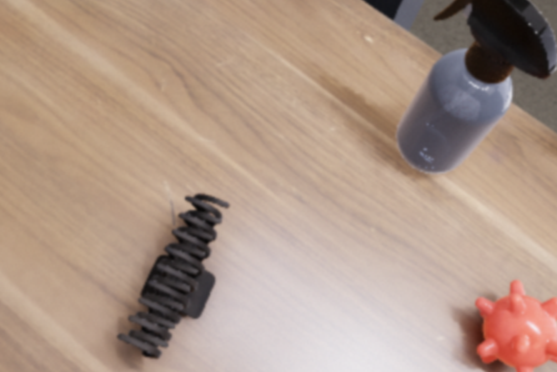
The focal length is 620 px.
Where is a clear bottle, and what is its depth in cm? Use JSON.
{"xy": [426, 140], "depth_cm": 47.1}
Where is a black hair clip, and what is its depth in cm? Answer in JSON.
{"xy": [175, 286], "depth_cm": 39.7}
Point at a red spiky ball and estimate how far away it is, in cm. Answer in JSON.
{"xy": [531, 344], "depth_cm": 41.3}
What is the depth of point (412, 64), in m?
0.569
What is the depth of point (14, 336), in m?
0.416
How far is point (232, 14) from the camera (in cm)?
56.5
